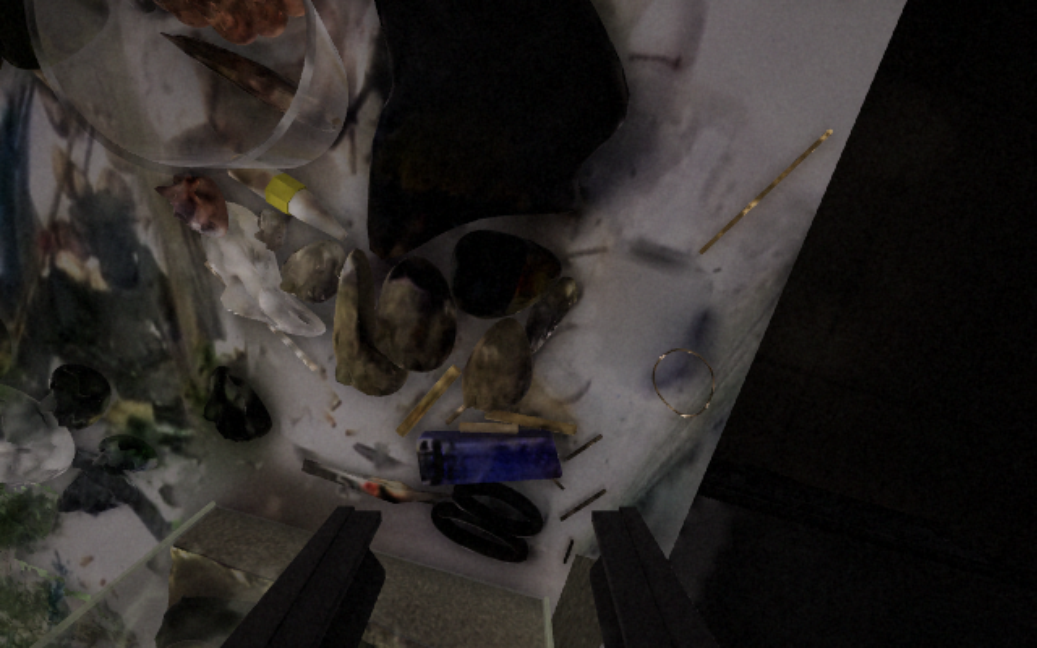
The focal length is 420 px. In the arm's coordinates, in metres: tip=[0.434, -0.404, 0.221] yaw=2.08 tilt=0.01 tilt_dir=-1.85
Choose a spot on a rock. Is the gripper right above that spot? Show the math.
Rock: at (488, 387)
Spot straight below the gripper: (504, 390)
Offset right in the image ≈ -0.010 m
Offset up in the image ≈ 0.003 m
Image right, in the arm's axes = (cos(yaw), sin(yaw)) = (cos(2.08), sin(2.08)) = (-0.487, 0.873)
Image up, in the arm's axes = (-sin(yaw), cos(yaw)) = (-0.873, -0.487)
Move = offset right × image right + offset up × image up = -0.010 × (-0.487, 0.873) + 0.003 × (-0.873, -0.487) = (0.002, -0.010) m
Target = tip + move = (0.434, -0.404) + (0.002, -0.010) = (0.436, -0.414) m
Length of the move = √(0.002² + (-0.010)²) = 0.010 m
Lined up (within 0.02 m)? 0.010 < 0.02, so yes
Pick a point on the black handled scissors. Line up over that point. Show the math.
Black handled scissors: at (352, 480)
Spot straight below the gripper: (504, 390)
Offset right in the image ≈ -0.101 m
Offset up in the image ≈ -0.068 m
Image right, in the arm's axes = (cos(yaw), sin(yaw)) = (cos(2.08), sin(2.08)) = (-0.487, 0.873)
Image up, in the arm's axes = (-sin(yaw), cos(yaw)) = (-0.873, -0.487)
Move = offset right × image right + offset up × image up = -0.101 × (-0.487, 0.873) + (-0.068) × (-0.873, -0.487) = (0.109, -0.055) m
Target = tip + move = (0.434, -0.404) + (0.109, -0.055) = (0.543, -0.459) m
Length of the move = √(0.109² + (-0.055)²) = 0.122 m
Lined up already (within 0.02 m)? 0.122 ≥ 0.02, so no
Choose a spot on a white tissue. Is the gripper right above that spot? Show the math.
White tissue: at (240, 295)
Spot straight below the gripper: (504, 390)
Offset right in the image ≈ -0.155 m
Offset up in the image ≈ 0.055 m
Image right, in the arm's axes = (cos(yaw), sin(yaw)) = (cos(2.08), sin(2.08)) = (-0.487, 0.873)
Image up, in the arm's axes = (-sin(yaw), cos(yaw)) = (-0.873, -0.487)
Move = offset right × image right + offset up × image up = -0.155 × (-0.487, 0.873) + 0.055 × (-0.873, -0.487) = (0.027, -0.162) m
Target = tip + move = (0.434, -0.404) + (0.027, -0.162) = (0.461, -0.566) m
Length of the move = √(0.027² + (-0.162)²) = 0.164 m
Lined up (within 0.02 m)? 0.164 ≥ 0.02, so no
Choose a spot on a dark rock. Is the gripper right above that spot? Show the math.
Dark rock: at (483, 277)
Spot straight below the gripper: (504, 390)
Offset right in the image ≈ -0.010 m
Offset up in the image ≈ 0.065 m
Image right, in the arm's axes = (cos(yaw), sin(yaw)) = (cos(2.08), sin(2.08)) = (-0.487, 0.873)
Image up, in the arm's axes = (-sin(yaw), cos(yaw)) = (-0.873, -0.487)
Move = offset right × image right + offset up × image up = -0.010 × (-0.487, 0.873) + 0.065 × (-0.873, -0.487) = (-0.052, -0.040) m
Target = tip + move = (0.434, -0.404) + (-0.052, -0.040) = (0.382, -0.444) m
Length of the move = √((-0.052)² + (-0.040)²) = 0.066 m
Lined up (within 0.02 m)? 0.066 ≥ 0.02, so no
